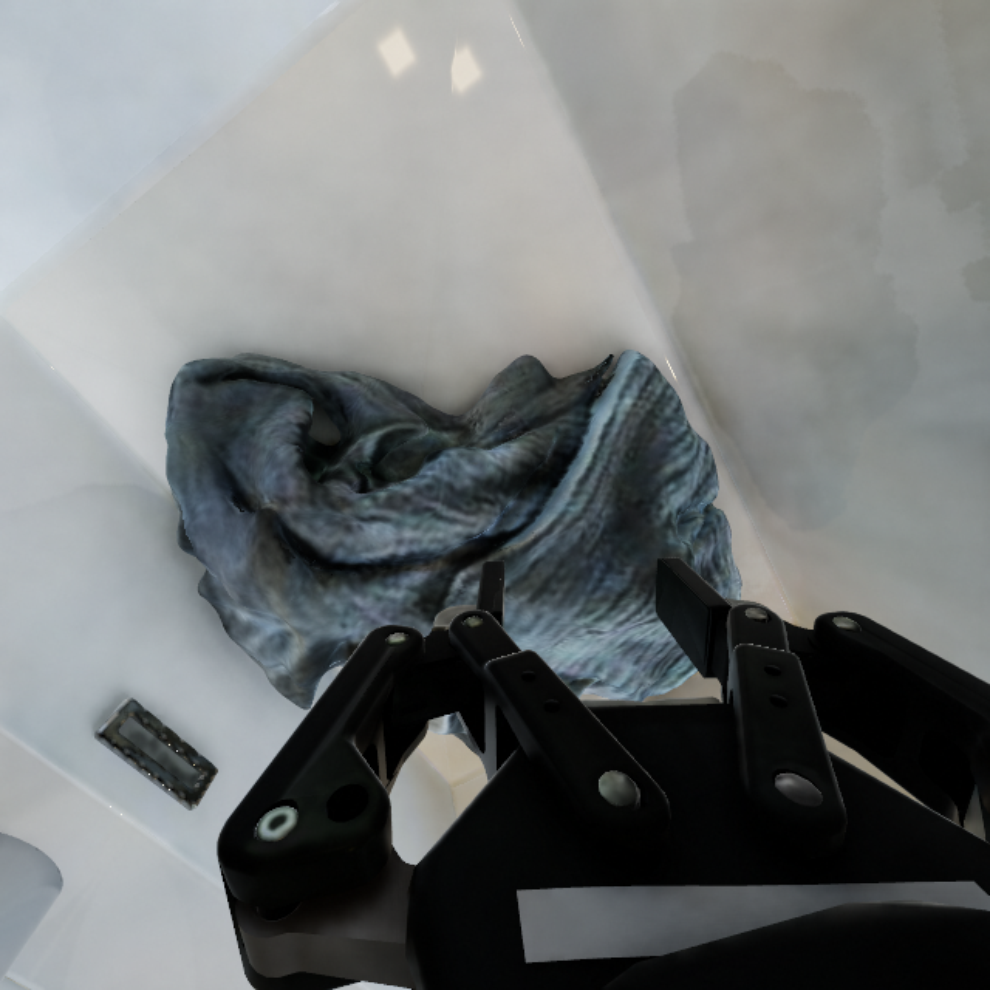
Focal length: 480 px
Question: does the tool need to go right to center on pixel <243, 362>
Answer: No

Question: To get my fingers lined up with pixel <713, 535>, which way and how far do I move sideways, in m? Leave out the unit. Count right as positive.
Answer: 0.074

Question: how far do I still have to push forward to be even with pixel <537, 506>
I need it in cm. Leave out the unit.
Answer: 3.6

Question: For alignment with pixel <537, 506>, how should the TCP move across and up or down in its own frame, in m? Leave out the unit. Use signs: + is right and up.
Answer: -0.011, 0.014

